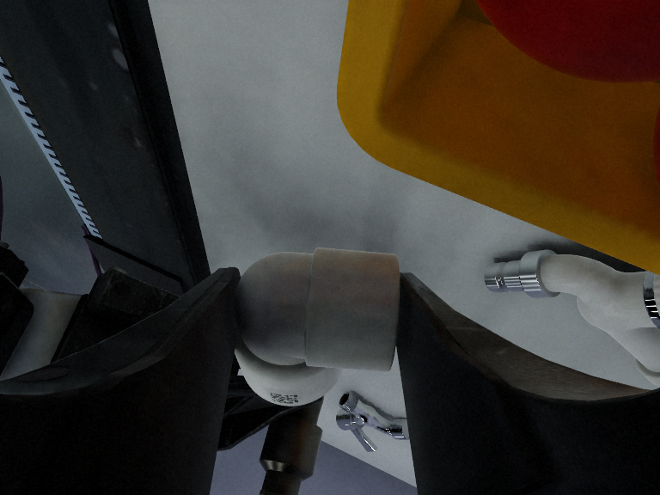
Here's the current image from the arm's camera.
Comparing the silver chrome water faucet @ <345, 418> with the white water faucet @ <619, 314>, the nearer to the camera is the white water faucet.
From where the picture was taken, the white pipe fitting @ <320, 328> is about 119 mm away.
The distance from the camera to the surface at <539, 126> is 140 mm.
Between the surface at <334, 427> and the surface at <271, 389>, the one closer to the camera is the surface at <271, 389>.
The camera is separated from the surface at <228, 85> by 240 mm.
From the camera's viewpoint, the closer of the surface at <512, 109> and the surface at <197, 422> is the surface at <197, 422>.
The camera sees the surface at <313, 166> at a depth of 260 mm.
